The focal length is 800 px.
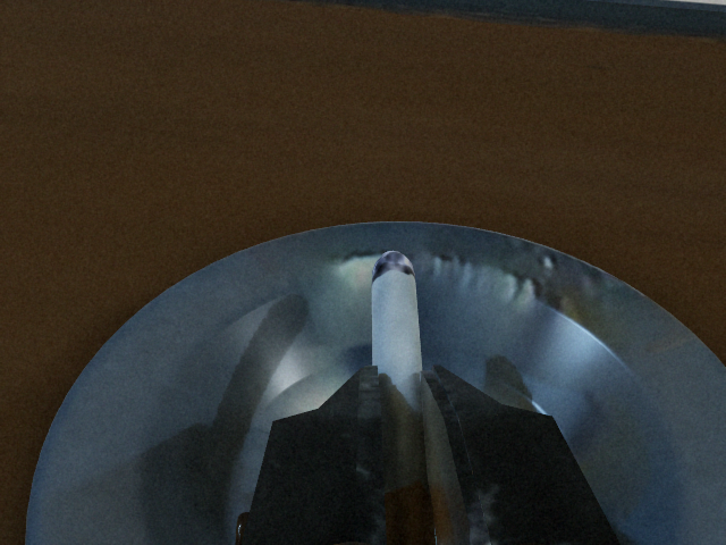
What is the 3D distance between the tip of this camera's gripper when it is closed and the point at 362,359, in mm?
43

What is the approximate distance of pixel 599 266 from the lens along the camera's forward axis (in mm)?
200

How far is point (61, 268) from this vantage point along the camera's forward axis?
20.0cm

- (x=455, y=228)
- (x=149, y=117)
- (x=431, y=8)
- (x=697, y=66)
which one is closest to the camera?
(x=455, y=228)

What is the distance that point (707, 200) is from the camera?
221mm

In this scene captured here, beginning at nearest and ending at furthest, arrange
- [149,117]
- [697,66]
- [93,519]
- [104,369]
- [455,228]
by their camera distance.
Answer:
[93,519] → [104,369] → [455,228] → [149,117] → [697,66]

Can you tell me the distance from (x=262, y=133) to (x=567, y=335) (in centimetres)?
13.0

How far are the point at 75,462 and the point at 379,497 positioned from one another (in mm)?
77

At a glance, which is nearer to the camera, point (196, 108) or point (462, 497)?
point (462, 497)

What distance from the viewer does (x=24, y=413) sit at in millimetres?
164

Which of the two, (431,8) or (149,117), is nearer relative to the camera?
(149,117)

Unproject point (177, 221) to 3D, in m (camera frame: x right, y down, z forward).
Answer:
(-0.050, -0.014, 0.215)

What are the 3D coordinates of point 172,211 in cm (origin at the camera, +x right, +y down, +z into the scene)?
(-5.2, -1.7, 21.8)

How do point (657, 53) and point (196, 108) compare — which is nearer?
point (196, 108)

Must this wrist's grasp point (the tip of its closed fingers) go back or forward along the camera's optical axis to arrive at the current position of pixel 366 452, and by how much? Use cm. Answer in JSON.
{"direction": "back", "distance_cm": 4.7}

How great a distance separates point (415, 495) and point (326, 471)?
0.032 meters

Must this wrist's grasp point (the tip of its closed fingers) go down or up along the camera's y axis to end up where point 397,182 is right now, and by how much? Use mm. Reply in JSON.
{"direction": "up", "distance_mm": 43}

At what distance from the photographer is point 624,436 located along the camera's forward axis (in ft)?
0.474

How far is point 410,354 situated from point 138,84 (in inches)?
7.42

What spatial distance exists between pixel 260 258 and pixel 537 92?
14.0 cm

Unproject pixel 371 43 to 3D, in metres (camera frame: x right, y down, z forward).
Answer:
(0.003, -0.086, 0.301)

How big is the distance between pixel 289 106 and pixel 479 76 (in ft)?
0.224

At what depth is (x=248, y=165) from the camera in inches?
9.30

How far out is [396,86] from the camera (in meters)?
0.274

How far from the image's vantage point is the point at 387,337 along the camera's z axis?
0.427 ft

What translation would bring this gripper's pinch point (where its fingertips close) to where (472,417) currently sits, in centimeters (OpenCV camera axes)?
(0.7, -0.1, -3.9)

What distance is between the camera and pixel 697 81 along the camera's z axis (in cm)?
27.7
